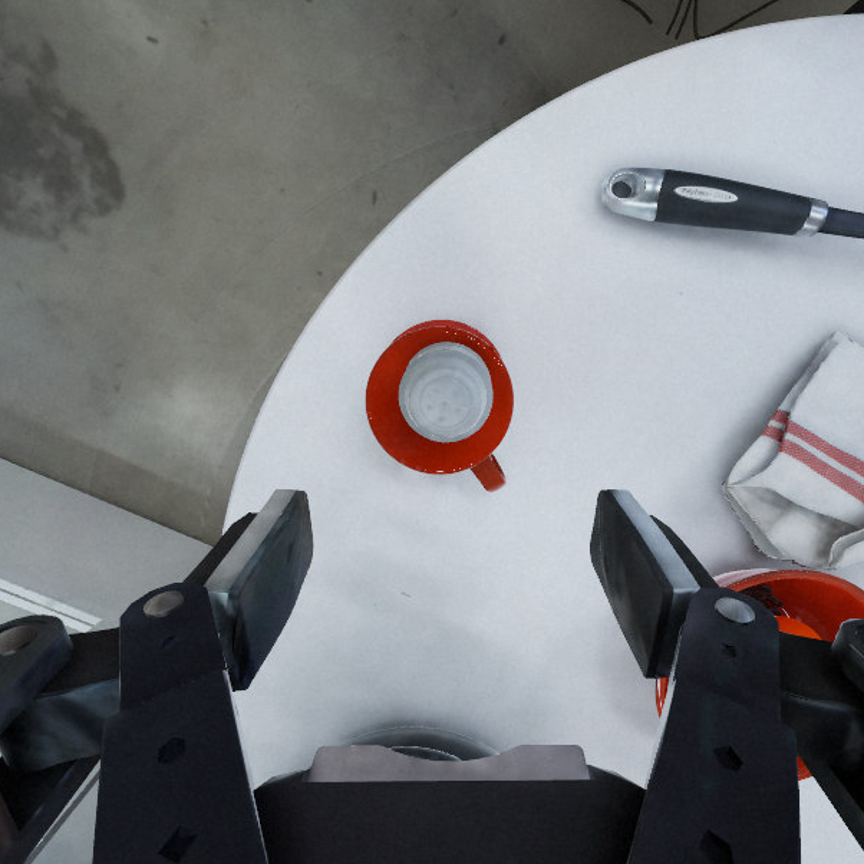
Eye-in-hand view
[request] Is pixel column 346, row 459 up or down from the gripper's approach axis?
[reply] It's down in the gripper's frame.
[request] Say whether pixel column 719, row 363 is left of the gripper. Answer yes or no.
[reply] no
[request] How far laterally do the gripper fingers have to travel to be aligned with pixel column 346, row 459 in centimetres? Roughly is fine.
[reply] Probably 8 centimetres left.
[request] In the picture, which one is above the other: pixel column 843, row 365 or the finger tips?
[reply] Pixel column 843, row 365 appears above the finger tips in the picture.
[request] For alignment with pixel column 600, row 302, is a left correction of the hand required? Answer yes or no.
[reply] no
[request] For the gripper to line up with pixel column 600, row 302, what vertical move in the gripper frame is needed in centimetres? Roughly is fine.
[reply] Approximately 3 centimetres up.
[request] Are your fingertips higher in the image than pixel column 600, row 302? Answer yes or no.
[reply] No.
